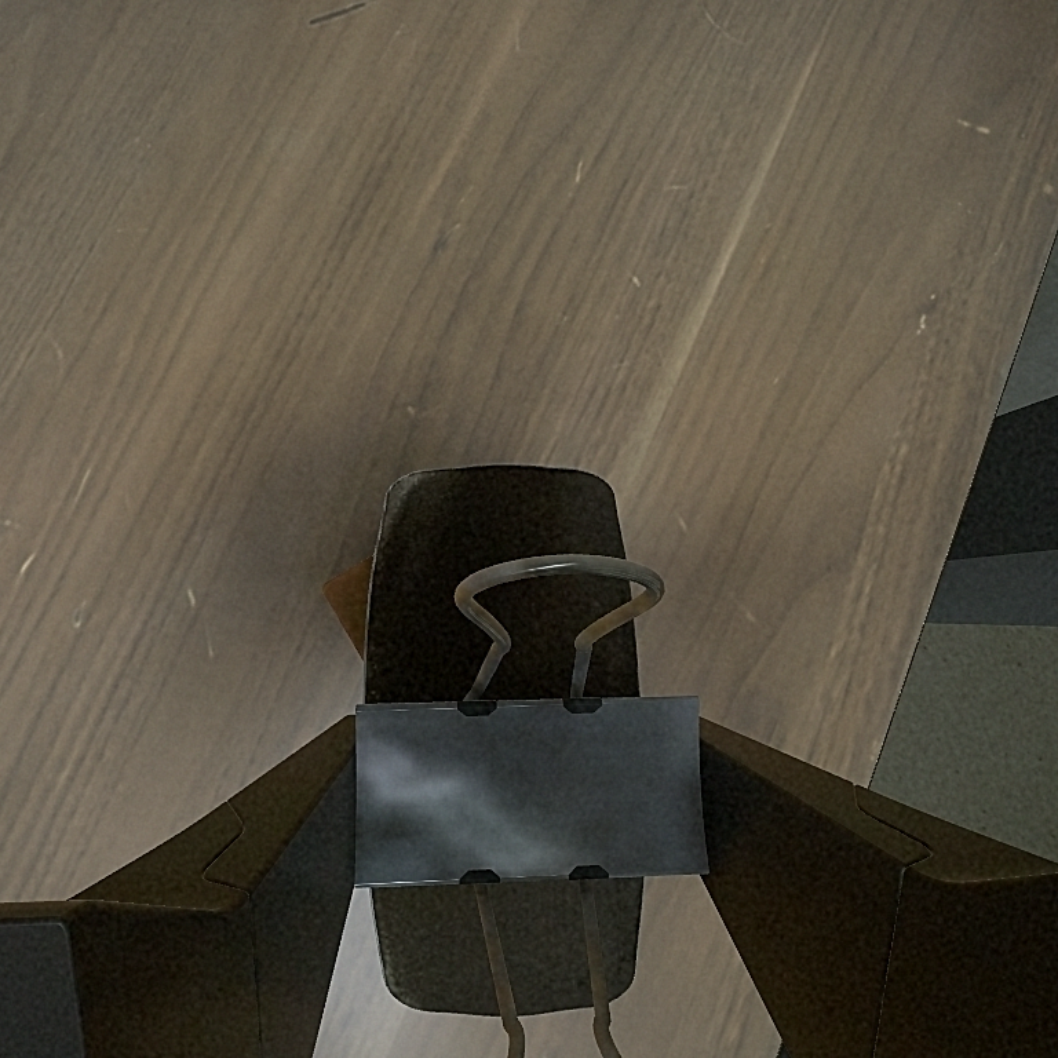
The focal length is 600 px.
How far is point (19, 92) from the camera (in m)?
0.215
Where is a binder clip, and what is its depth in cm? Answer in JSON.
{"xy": [562, 756], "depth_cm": 8.8}
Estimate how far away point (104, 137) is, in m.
0.214
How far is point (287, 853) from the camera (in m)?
0.061
